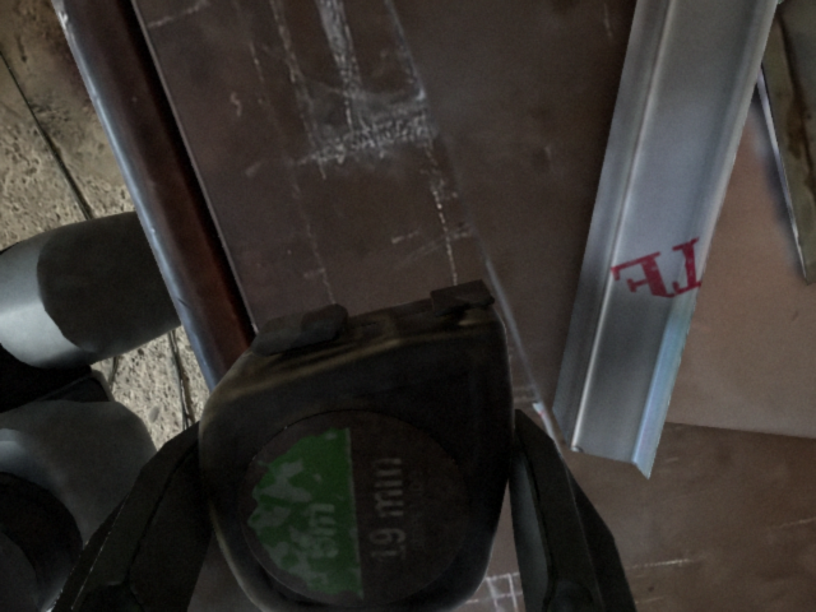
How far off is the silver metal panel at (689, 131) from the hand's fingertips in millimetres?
147 mm

